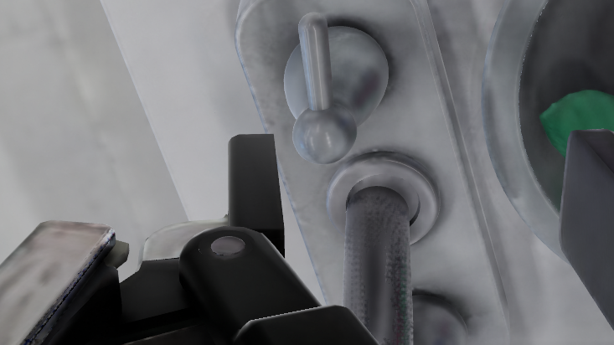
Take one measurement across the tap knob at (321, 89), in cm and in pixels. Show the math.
Physical size ≈ 2.7 cm
Opposite edges: (284, 78), (376, 106)
Size in pixels = √((376 − 284)² + (106 − 78)²) = 96 px
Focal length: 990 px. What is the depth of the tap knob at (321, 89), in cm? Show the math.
Depth = focal length × physical size ÷ size in pixels = 990 × 2.7 ÷ 96 = 27.8 cm
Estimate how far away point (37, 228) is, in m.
0.117
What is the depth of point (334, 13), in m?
0.288
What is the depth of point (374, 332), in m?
0.247
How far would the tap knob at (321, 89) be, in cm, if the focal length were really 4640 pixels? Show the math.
Depth = focal length × physical size ÷ size in pixels = 4640 × 2.7 ÷ 96 = 130.5 cm
